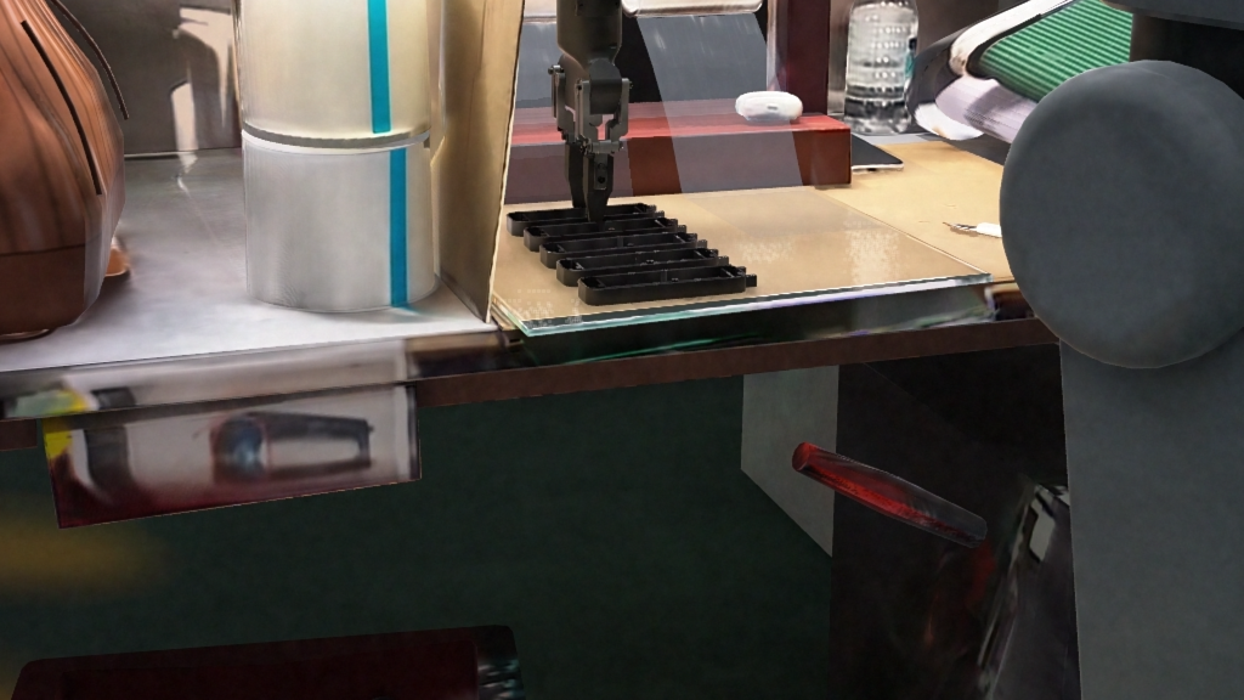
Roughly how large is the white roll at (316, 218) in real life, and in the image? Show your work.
Physical size ≈ 12.8 cm
Opposite edges: (244, 221), (432, 215)
Apparent size = √((432 − 244)² + (221 − 215)²) = 188 px
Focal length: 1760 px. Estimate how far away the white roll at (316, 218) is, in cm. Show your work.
Depth = focal length × physical size ÷ apparent size = 1760 × 12.8 ÷ 188 = 119.8 cm
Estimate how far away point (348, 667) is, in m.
1.575
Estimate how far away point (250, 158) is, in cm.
118.2
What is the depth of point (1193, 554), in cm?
84.7
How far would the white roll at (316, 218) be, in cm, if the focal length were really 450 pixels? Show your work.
Depth = focal length × physical size ÷ apparent size = 450 × 12.8 ÷ 188 = 30.6 cm
